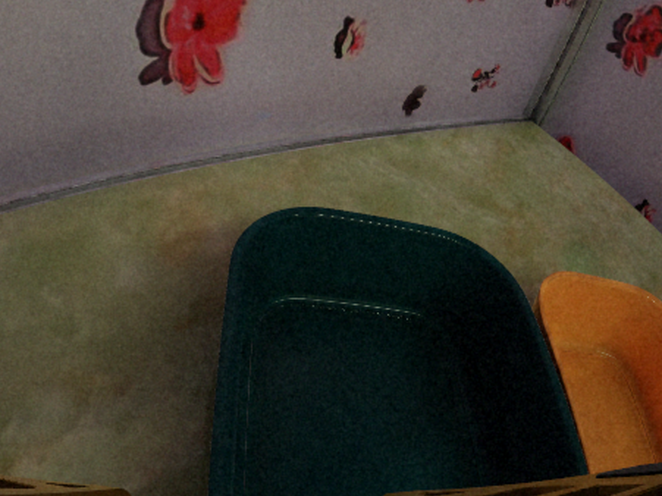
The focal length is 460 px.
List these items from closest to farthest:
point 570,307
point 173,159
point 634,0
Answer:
point 570,307, point 173,159, point 634,0

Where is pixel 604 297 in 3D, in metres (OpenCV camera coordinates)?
(0.198, 0.034, 0.295)

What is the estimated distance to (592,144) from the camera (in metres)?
0.67

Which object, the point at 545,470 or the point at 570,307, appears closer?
the point at 545,470

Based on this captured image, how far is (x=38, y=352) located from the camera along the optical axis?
20.9cm

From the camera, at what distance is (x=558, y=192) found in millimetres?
519

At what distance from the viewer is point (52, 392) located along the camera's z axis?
0.20m

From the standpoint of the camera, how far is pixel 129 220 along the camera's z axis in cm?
29.6

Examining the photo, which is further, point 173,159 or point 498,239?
point 498,239

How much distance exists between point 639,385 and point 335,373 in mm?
255

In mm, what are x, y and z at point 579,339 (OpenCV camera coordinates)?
(192, 69, 318)

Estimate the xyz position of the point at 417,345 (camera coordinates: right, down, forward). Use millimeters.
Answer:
(55, 61, 284)

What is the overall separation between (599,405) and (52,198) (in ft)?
1.42

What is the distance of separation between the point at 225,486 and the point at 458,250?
189mm

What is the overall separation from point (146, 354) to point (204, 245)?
0.302ft

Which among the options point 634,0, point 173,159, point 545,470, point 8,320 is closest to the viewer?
point 545,470

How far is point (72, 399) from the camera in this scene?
0.651ft

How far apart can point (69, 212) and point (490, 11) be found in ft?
1.67

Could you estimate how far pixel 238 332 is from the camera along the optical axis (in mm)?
202

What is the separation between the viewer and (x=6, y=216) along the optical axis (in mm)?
265

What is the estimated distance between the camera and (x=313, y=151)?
0.42m

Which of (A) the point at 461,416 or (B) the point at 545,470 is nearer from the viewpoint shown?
(B) the point at 545,470

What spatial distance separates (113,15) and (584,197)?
556 mm
